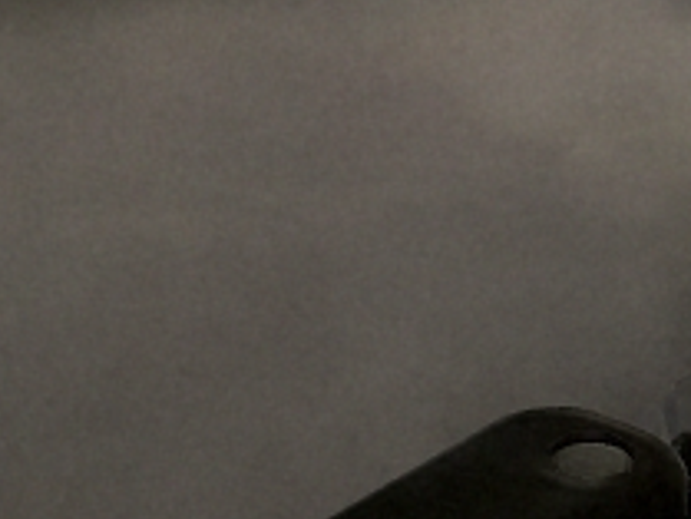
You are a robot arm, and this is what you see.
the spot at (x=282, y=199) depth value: 19.0cm
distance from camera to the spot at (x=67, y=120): 19.7cm
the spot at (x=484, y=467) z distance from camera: 11.9cm
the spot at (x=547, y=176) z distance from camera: 19.1cm
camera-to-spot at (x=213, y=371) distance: 17.7cm
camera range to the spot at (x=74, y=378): 17.7cm
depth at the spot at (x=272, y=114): 19.7cm
